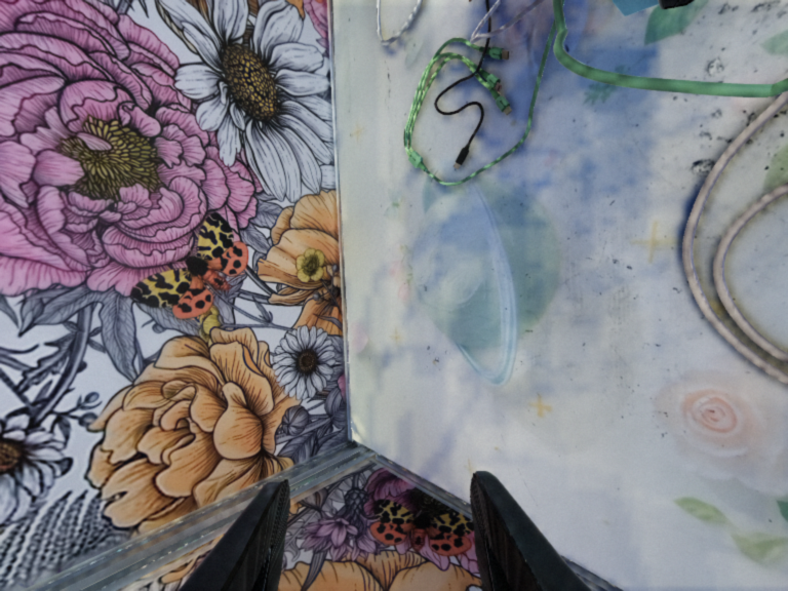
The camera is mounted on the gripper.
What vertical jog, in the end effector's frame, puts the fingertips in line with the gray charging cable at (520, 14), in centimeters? The up/down offset of the gray charging cable at (520, 14) from the tool axis, in gripper coordinates, is 18.4 cm up.
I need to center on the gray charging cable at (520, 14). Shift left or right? Right, as far as I can tell.
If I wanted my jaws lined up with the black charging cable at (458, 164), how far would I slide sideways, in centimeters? Best guess: 9.2 cm right.
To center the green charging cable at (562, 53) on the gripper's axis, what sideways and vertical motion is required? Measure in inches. The gripper should go 3.0 in right and 4.9 in up.
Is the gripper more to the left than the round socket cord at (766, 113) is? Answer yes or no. yes
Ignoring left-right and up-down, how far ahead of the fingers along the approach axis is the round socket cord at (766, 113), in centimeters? Around 17.1 cm forward.
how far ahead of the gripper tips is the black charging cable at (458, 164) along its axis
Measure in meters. Approx. 0.354 m.
